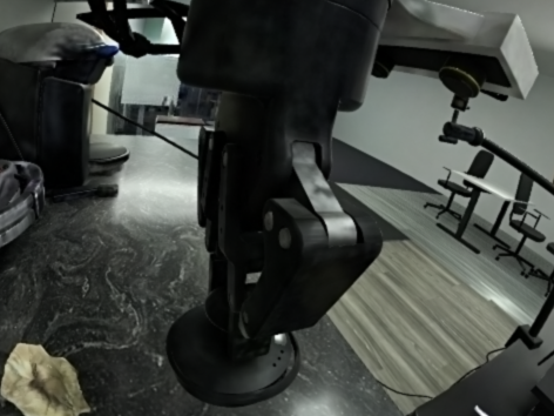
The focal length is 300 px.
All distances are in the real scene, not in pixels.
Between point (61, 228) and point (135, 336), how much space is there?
0.25 meters

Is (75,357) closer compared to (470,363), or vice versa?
(75,357)

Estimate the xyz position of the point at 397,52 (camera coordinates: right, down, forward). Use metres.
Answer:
(0.062, -0.086, 0.141)

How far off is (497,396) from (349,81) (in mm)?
580

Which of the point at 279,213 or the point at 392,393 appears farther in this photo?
the point at 392,393

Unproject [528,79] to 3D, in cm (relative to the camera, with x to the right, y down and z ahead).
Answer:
(10.8, -6.1, 9.3)

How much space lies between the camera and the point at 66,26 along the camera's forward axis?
1.370 feet

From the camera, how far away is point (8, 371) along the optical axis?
0.15m

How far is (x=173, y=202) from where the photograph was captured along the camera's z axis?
1.805 ft

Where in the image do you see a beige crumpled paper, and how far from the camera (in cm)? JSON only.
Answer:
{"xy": [35, 394], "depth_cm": 13.1}

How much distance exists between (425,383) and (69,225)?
155.6cm

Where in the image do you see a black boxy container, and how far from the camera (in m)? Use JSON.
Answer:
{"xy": [67, 106], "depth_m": 0.449}

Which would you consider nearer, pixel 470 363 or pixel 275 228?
pixel 275 228

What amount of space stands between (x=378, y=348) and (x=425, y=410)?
3.903 feet

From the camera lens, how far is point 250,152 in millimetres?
102

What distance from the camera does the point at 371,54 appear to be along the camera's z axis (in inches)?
3.66

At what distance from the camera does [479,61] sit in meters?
0.10

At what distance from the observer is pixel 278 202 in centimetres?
8.0

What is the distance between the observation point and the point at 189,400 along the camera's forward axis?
21.0 centimetres
